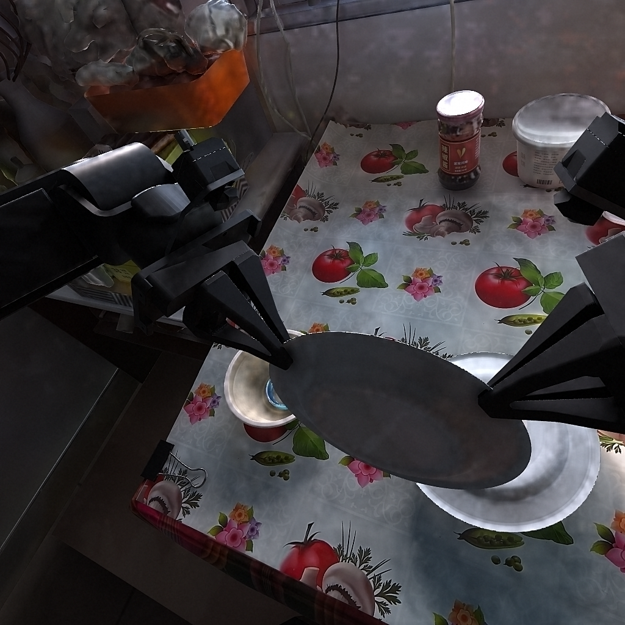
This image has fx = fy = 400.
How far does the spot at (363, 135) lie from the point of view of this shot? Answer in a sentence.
Along the camera's viewing axis, the spot at (363, 135) is 32.4 inches out.

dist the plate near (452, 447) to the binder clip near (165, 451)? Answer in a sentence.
The distance separating the plate near (452, 447) and the binder clip near (165, 451) is roughly 16.8 inches.

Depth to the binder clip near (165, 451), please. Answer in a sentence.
Relative to the camera, the binder clip near (165, 451) sits at a depth of 21.7 inches.

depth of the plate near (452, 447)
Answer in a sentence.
As far as I can tell, the plate near (452, 447) is 10.0 inches from the camera.

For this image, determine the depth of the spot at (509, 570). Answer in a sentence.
As far as I can tell, the spot at (509, 570) is 15.0 inches from the camera.

